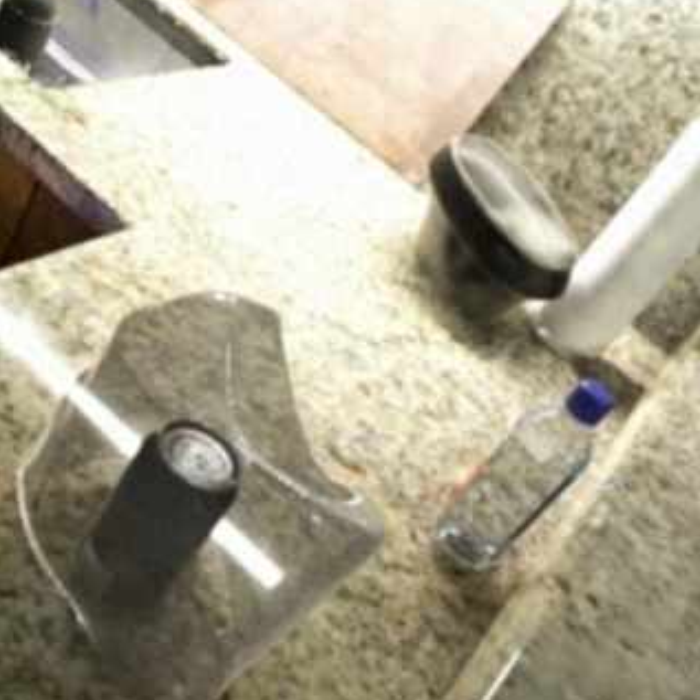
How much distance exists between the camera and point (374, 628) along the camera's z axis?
0.784 m

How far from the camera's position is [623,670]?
703mm

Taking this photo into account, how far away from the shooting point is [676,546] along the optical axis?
86.2cm

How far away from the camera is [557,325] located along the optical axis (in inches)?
51.25

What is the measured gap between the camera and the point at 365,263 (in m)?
1.222

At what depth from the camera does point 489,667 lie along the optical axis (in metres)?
0.646

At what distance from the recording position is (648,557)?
826mm
